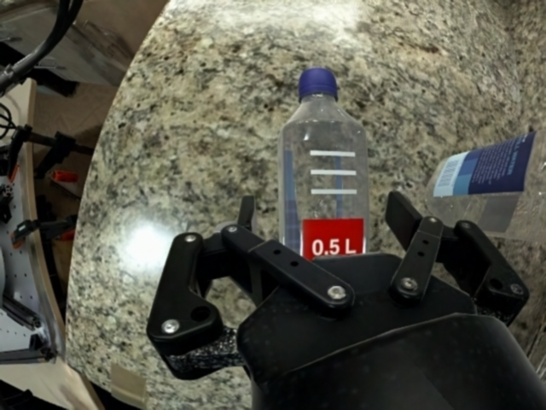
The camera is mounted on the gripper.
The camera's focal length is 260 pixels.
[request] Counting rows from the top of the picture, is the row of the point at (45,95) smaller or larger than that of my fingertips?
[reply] smaller
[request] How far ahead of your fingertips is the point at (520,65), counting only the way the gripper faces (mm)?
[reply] 116 millimetres
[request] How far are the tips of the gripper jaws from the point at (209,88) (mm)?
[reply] 144 millimetres
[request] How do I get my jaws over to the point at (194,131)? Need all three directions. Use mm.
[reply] left by 100 millimetres, then up by 34 millimetres, then forward by 70 millimetres
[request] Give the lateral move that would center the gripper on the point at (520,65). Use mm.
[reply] right by 333 millimetres
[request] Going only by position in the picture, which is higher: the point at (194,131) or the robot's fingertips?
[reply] the point at (194,131)
